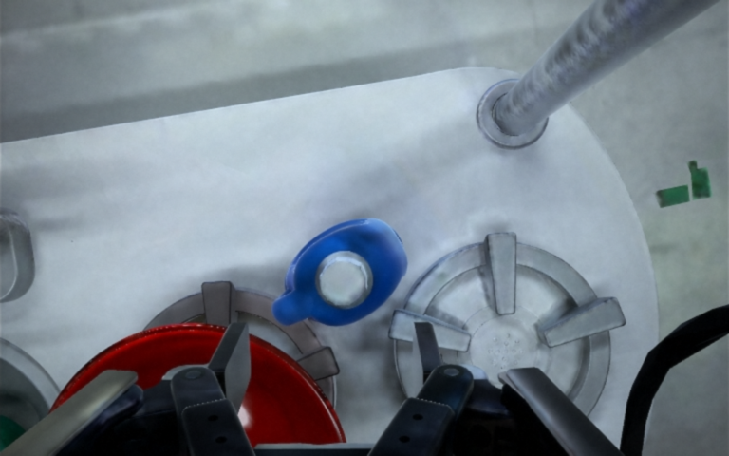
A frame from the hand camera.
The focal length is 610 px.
In this picture, how far from the camera is the surface at (x=663, y=393) in millimetres? Digits only.

816

In this picture, how far from the camera is the surface at (x=259, y=417) in millimetres? Digits only.

352

In this picture, how far from the camera is the surface at (x=707, y=307) in millimetres? Digits only.

817

In this picture, how far from the camera is the surface at (x=436, y=294) in millimetres? Digits only.

368

In this picture, how far from the camera is the surface at (x=294, y=427) in millimetres? Digits only.

348

